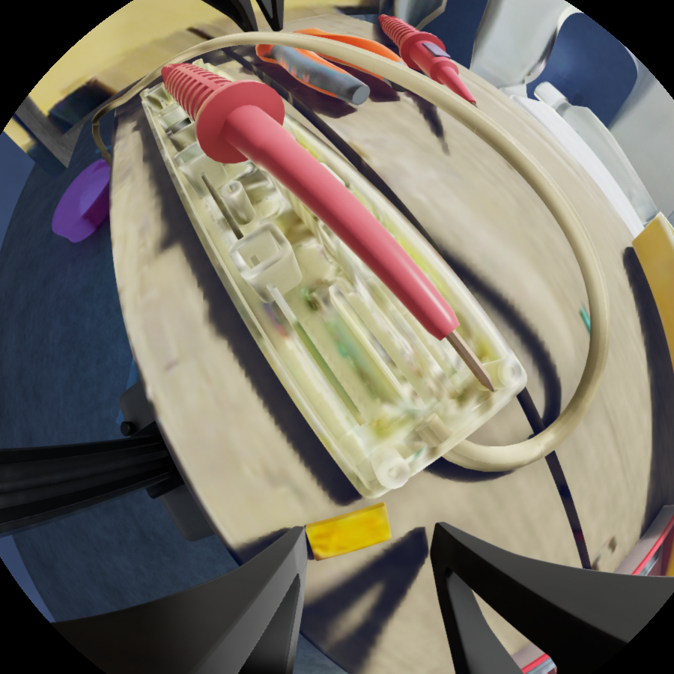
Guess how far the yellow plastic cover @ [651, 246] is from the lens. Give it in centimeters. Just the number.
7.3

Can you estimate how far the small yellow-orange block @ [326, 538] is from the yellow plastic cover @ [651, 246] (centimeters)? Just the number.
19.8

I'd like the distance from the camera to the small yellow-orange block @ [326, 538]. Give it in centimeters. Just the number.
6.8

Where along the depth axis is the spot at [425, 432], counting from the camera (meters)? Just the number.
0.070

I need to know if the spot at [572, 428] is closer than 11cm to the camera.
yep

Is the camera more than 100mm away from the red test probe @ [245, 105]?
nope

